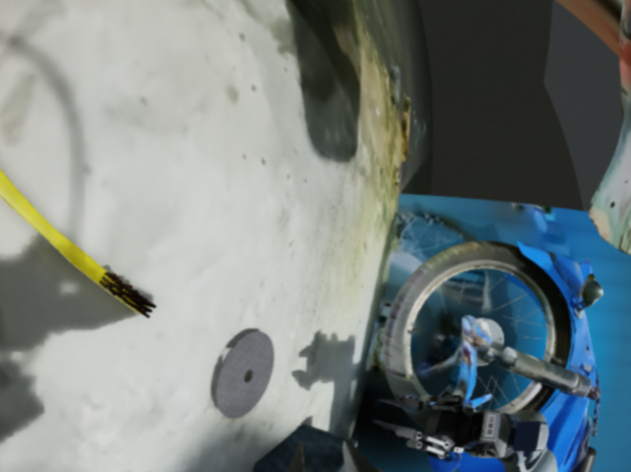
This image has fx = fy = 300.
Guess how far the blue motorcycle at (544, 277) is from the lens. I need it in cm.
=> 63 centimetres.
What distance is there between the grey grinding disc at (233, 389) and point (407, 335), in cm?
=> Close to 61 centimetres.
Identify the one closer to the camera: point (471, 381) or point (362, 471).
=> I'd say point (362, 471).
